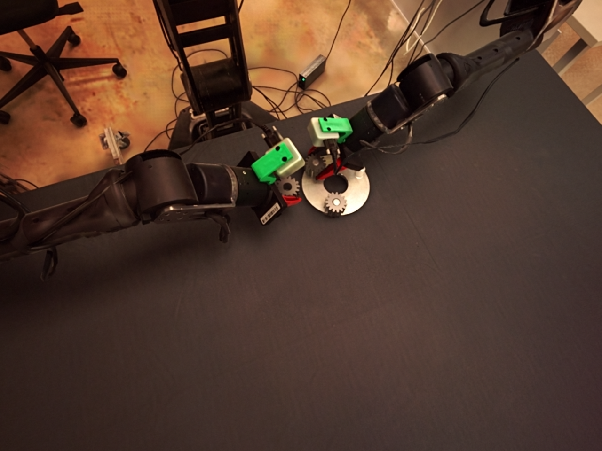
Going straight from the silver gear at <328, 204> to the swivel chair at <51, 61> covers 1908 mm.
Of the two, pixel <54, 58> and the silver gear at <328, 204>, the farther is pixel <54, 58>.
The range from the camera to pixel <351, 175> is 630 mm.
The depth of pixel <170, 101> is 1777 mm.
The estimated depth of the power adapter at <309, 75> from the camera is 1804 mm.
